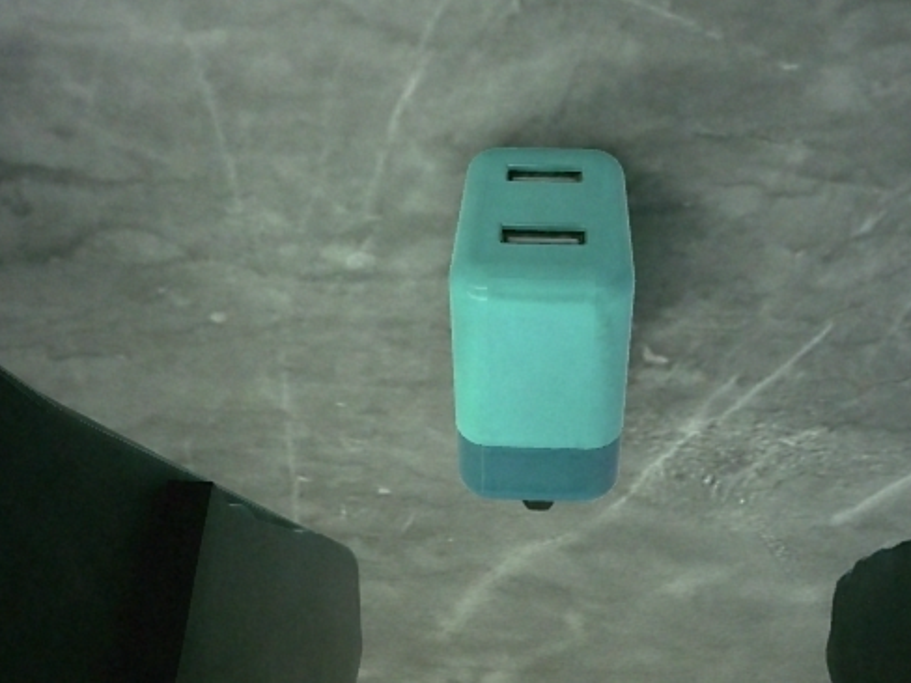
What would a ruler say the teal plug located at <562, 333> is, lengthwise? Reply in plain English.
It comes to about 5.9 centimetres.
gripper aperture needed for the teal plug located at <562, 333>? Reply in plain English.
2.6 centimetres, roughly.
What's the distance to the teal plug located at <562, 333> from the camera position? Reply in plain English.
Its depth is about 13.5 centimetres.
